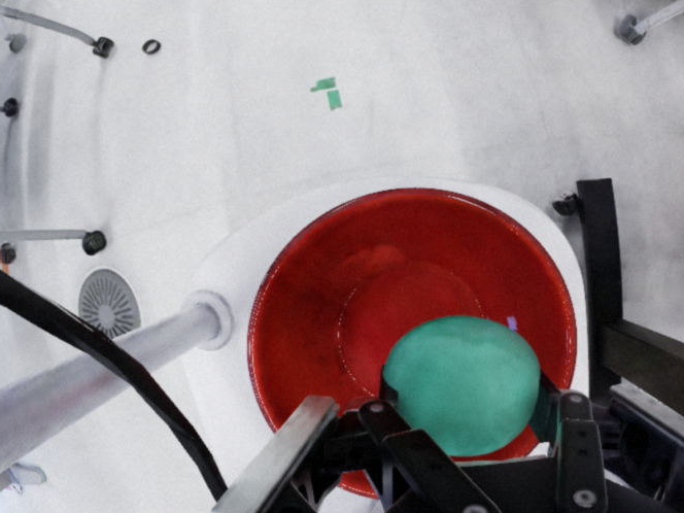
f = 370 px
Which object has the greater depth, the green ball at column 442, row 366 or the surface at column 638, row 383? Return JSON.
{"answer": "surface at column 638, row 383"}
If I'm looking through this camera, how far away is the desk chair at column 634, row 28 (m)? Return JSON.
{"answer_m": 0.503}
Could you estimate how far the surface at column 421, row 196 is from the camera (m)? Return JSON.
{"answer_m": 0.152}
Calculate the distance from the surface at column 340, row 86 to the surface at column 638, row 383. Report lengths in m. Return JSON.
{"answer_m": 0.740}
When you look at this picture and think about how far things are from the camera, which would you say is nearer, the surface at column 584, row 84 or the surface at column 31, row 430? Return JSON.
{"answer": "surface at column 31, row 430"}
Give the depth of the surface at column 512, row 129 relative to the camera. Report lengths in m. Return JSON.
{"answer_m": 0.621}
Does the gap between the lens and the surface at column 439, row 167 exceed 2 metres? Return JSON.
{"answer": false}
